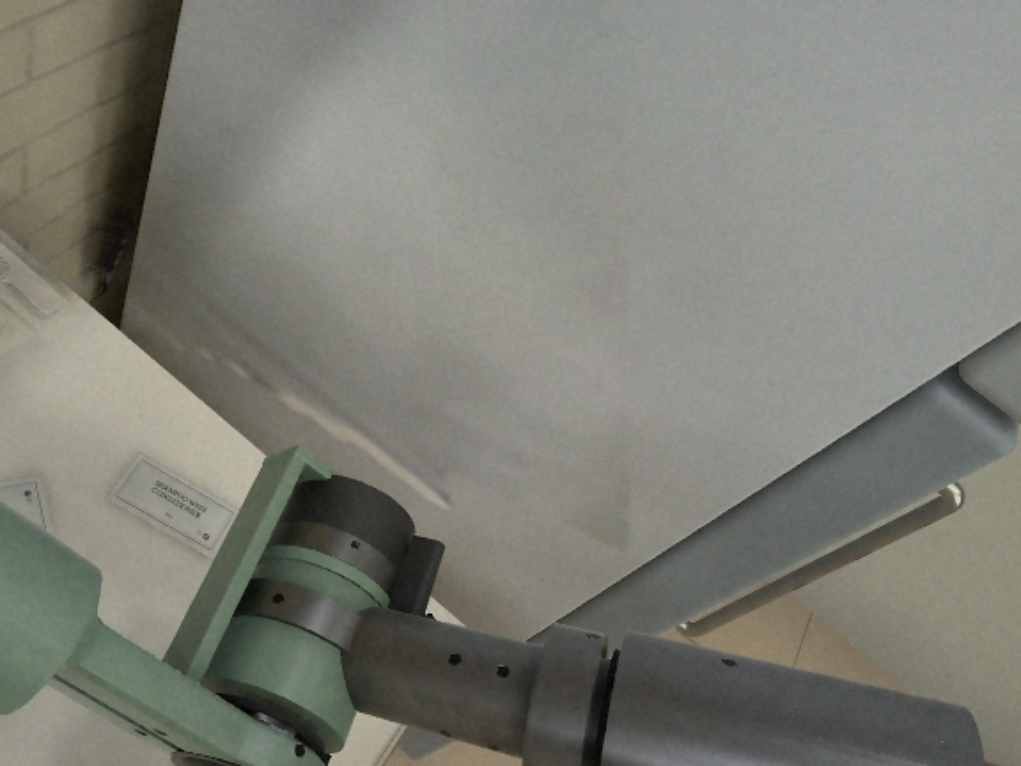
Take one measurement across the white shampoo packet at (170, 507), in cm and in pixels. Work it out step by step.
Physical size ≈ 4.5 cm
Opposite edges: (159, 528), (187, 479)
Size in pixels = √((187 − 159)² + (528 − 479)²) = 56 px
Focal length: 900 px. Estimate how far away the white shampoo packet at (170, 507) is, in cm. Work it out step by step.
Depth = focal length × physical size ÷ size in pixels = 900 × 4.5 ÷ 56 = 72.3 cm
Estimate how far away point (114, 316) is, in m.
1.337
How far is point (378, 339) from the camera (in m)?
0.887
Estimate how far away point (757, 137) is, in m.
0.569
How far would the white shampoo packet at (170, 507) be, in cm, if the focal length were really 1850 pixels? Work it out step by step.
Depth = focal length × physical size ÷ size in pixels = 1850 × 4.5 ÷ 56 = 148.7 cm
